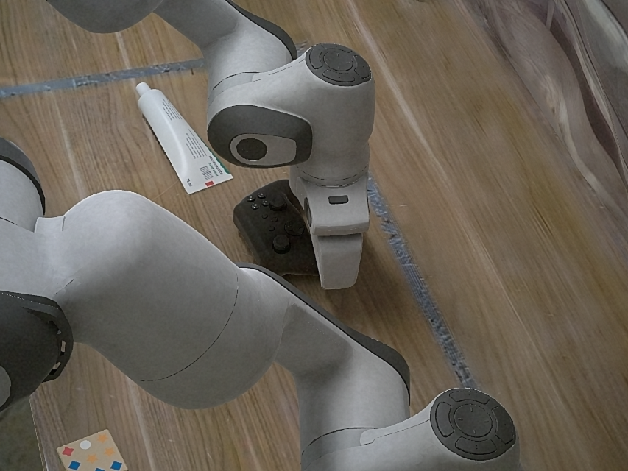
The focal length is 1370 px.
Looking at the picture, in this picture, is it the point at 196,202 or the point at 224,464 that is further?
the point at 196,202

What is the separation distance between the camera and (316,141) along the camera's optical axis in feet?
4.734

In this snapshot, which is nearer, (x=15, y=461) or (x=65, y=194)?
(x=65, y=194)

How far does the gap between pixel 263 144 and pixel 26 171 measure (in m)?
0.502

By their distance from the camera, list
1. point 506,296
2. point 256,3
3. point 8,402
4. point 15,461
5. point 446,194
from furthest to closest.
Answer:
1. point 15,461
2. point 256,3
3. point 446,194
4. point 506,296
5. point 8,402

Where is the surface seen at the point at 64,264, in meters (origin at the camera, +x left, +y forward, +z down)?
(0.162, 0.889, 0.019)

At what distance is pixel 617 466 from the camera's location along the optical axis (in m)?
1.464

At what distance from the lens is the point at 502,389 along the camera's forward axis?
1.529 m

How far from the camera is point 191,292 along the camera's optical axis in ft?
2.993

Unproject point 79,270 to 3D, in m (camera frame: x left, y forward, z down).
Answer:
(0.152, 0.886, 0.023)

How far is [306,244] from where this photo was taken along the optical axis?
1610 mm

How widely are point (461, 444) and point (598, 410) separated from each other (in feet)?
1.612

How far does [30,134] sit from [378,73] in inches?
18.98

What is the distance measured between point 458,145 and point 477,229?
0.507 ft

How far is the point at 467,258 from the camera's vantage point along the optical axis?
5.460 feet

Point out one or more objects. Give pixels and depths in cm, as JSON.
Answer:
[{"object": "white toothpaste tube", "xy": [173, 134], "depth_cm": 175.7}]

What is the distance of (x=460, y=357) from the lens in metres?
1.558

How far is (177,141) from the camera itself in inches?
68.99
